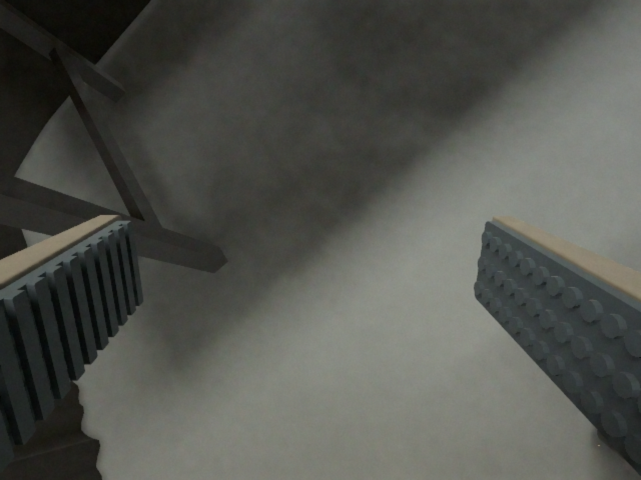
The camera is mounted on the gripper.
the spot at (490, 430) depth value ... 58 centimeters
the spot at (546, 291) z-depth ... 7 centimeters
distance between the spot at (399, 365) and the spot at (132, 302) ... 62 centimeters
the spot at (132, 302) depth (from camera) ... 8 centimeters
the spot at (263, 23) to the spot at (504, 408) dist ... 93 centimeters
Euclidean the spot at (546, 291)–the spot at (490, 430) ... 62 centimeters
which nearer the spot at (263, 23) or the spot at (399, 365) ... the spot at (399, 365)
